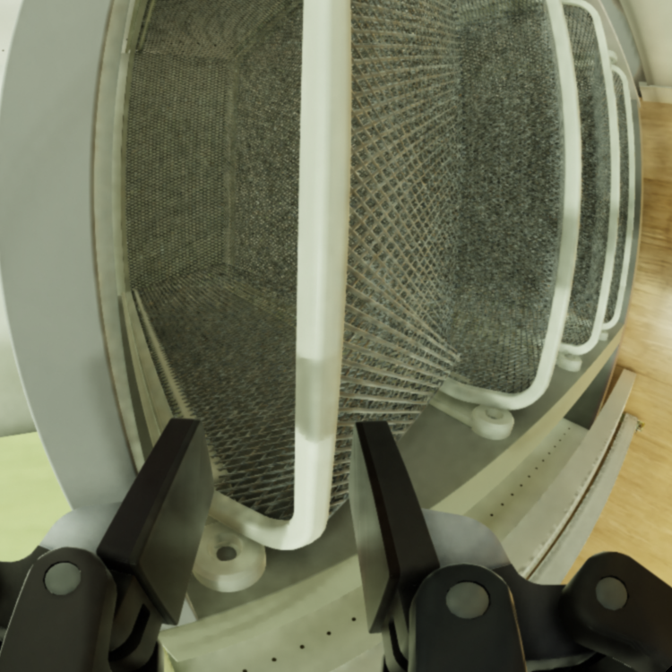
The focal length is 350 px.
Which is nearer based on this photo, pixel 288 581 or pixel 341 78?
pixel 341 78

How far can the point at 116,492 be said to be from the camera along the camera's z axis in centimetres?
6.0

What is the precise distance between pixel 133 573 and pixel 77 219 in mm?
55

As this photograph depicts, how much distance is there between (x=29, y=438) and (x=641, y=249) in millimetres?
1226

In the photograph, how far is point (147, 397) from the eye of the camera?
210 millimetres

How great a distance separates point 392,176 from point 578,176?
15.5 centimetres

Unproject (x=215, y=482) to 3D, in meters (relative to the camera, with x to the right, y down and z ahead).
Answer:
(-0.053, 0.067, 0.140)

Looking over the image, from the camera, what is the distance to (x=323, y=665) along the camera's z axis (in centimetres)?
23.1

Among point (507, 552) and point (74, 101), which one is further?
point (507, 552)

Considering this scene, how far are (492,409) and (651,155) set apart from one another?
72.9cm

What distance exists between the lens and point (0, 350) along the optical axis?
0.413 m

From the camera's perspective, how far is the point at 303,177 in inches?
2.79

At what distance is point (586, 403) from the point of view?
0.623m

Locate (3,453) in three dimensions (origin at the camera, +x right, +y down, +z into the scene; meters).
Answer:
(-0.530, 0.201, 0.348)

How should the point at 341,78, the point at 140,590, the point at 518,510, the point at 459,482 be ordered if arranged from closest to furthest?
the point at 140,590 < the point at 341,78 < the point at 459,482 < the point at 518,510

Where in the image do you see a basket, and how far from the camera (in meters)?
(323,257), 0.072 meters

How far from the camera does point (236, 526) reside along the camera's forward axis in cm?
12.1

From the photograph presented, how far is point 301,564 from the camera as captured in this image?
121 mm
